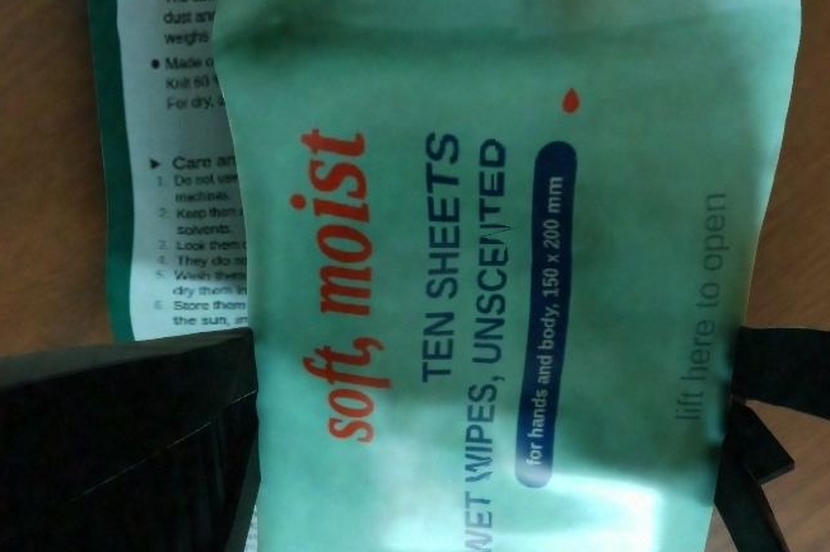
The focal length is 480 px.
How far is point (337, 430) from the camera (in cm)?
7.2
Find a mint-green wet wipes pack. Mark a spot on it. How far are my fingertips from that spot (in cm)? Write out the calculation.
Where the fingertips would meet: pixel (466, 363), depth ≈ 9.1 cm
Mint-green wet wipes pack: pixel (479, 102), depth ≈ 6.1 cm
Forward = object depth − fingertip depth = 6.1 − 9.1 = -3.0 cm
Right of the fingertips ≈ -0.2 cm
Down from the fingertips ≈ -3.9 cm
Straight-line distance = √(forward² + right² + down²) = √((-3.0)² + (-0.2)² + (-3.9)²) = 4.9 cm
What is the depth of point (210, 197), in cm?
10.0
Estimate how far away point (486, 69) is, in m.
0.064
